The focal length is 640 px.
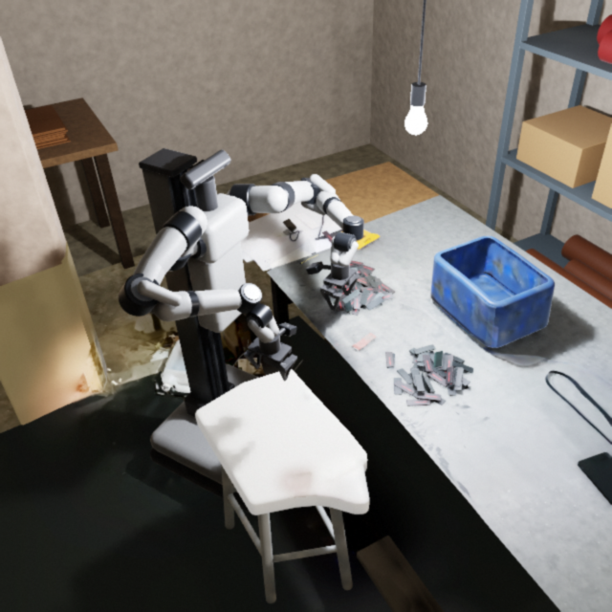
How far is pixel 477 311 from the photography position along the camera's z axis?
1.88 m

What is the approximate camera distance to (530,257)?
7.558 ft

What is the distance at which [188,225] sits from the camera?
1619 mm

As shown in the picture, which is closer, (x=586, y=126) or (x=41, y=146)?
(x=586, y=126)

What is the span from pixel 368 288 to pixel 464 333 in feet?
1.16

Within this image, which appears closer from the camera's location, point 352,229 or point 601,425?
point 601,425

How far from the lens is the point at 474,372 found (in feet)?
6.10

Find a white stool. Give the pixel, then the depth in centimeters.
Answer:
(278,436), 183.8 centimeters

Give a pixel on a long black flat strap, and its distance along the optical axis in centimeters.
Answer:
(601, 409), 172.3 centimeters

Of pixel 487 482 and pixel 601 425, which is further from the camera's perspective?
pixel 601 425

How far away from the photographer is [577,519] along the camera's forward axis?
4.835 ft

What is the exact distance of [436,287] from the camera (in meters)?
2.05

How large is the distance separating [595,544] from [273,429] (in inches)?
34.38

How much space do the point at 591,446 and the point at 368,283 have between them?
2.815 feet

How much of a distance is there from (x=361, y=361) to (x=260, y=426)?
355mm

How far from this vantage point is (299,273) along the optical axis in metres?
2.28

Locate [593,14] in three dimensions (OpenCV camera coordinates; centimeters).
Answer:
(121.4, -123.0, 269.8)

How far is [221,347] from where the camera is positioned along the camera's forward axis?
2257 mm

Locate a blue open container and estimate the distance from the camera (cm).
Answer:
[499,308], 180.7 cm

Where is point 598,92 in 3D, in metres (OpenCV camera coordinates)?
(1.318, -0.964, 2.881)
